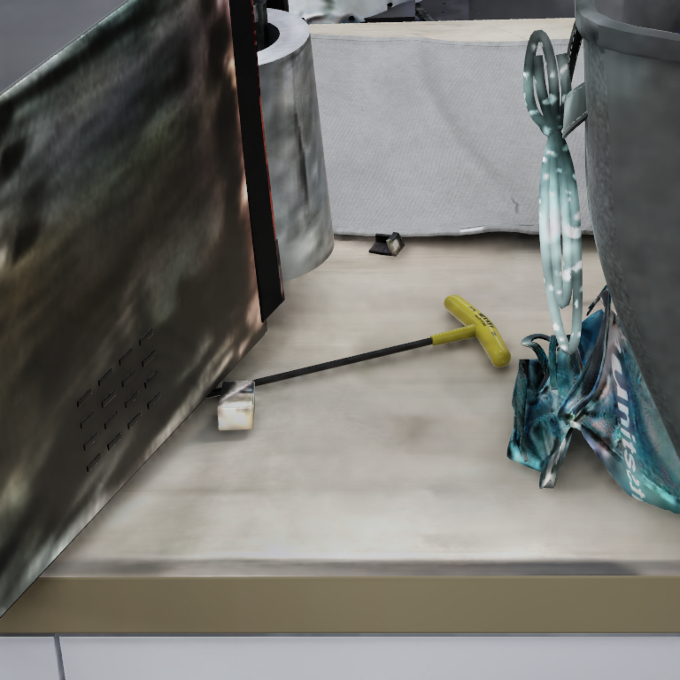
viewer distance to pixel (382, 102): 1.69 meters
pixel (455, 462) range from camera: 1.23 meters
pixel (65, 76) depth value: 1.06 meters
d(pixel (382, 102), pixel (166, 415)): 0.54 meters
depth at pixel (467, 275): 1.43 meters
